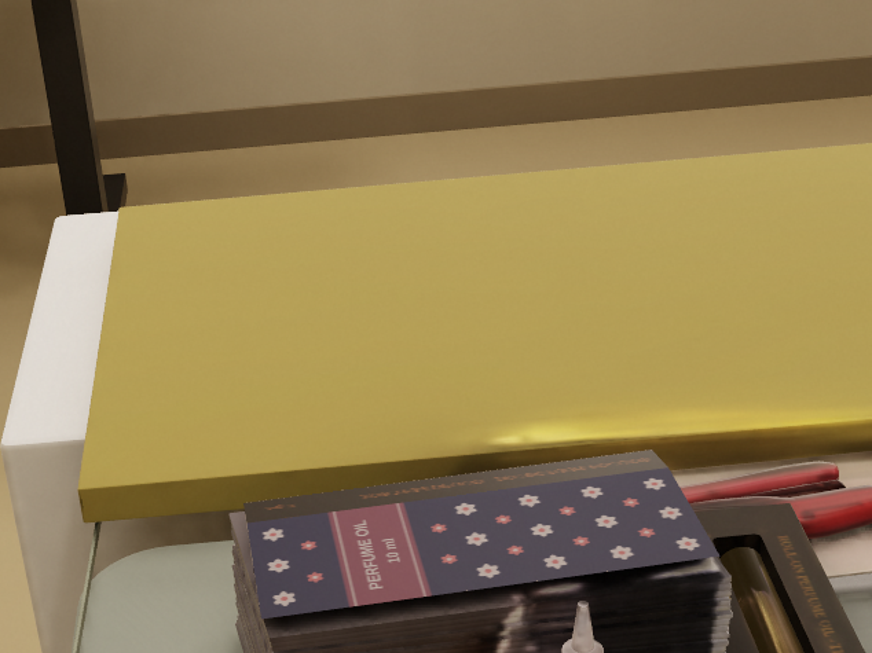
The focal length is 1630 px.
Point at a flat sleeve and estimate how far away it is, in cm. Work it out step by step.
Location: (614, 499)
Edges: (251, 561), (688, 501)
Span in the image = sqrt((688 - 251)^2 + (561 - 501)^2) = 441 px
Actual span: about 16.4 cm
Depth = focal length * actual span / span in the image = 1630 * 16.4 / 441 = 60.6 cm
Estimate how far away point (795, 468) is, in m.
0.729
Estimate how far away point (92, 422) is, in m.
0.802
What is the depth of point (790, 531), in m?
0.681
